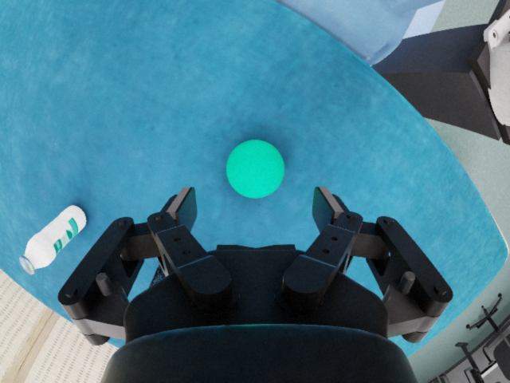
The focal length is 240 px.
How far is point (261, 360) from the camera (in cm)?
2.4
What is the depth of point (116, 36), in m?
0.185
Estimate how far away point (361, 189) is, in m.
0.262
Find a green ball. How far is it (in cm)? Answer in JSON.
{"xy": [253, 167], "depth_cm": 19.5}
